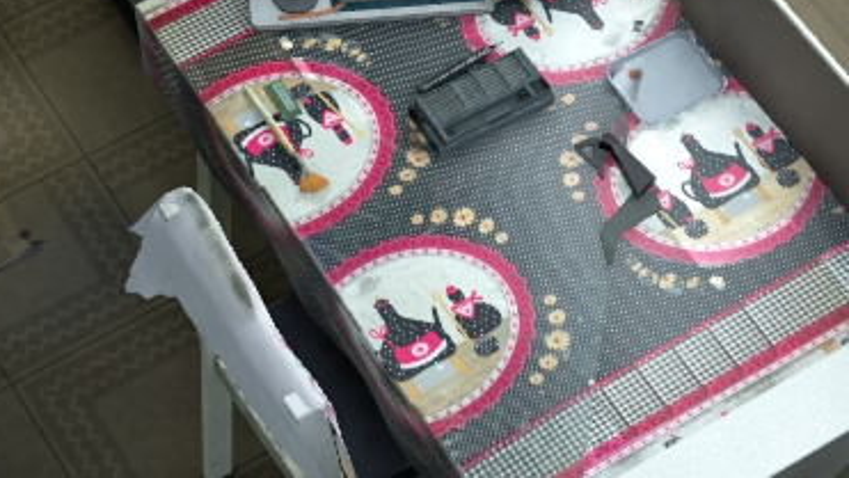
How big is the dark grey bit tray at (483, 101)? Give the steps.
Physical span ≈ 18.5 cm
Edges: (428, 125), (537, 70)
Apparent span = √((537 - 428)² + (125 - 70)²) = 122 px
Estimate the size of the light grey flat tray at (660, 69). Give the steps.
Physical span ≈ 14.5 cm
Edges: (624, 98), (708, 55)
Apparent span = √((708 - 624)² + (98 - 55)²) = 94 px
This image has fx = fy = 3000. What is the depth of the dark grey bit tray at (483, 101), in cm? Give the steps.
Distance = focal length × physical span / apparent span = 3000 × 18.5 / 122 = 454.9 cm
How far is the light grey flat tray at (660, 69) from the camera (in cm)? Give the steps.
Distance = focal length × physical span / apparent span = 3000 × 14.5 / 94 = 462.8 cm
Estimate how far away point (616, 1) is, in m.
4.465
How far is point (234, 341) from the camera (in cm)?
401.5
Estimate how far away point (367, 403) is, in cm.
437.7
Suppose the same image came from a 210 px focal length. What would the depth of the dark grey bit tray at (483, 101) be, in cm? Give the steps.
Distance = focal length × physical span / apparent span = 210 × 18.5 / 122 = 31.8 cm
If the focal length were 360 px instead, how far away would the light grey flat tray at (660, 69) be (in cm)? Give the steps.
Distance = focal length × physical span / apparent span = 360 × 14.5 / 94 = 55.5 cm
